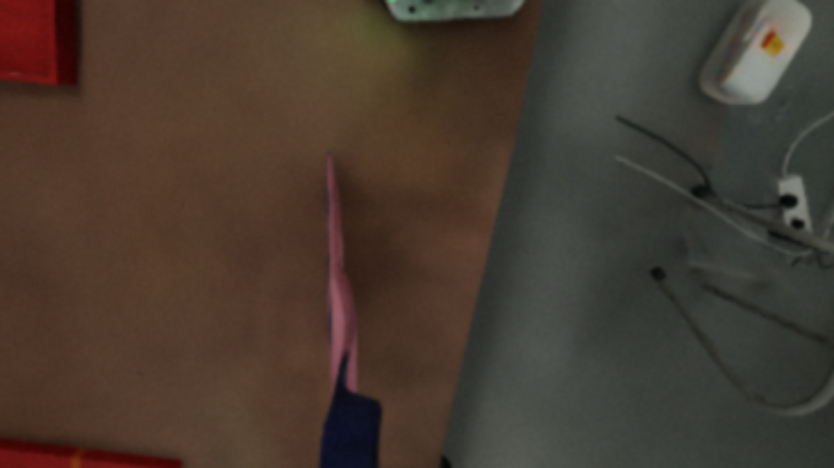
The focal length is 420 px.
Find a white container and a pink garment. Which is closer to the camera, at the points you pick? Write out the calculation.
White container: pixel (785, 26), depth ~ 115.4 cm
Pink garment: pixel (353, 421), depth ~ 8.6 cm
Comparison: 8.6 < 115.4
Answer: pink garment
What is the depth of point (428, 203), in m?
0.608
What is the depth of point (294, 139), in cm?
59.3
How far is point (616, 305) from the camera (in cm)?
141.1
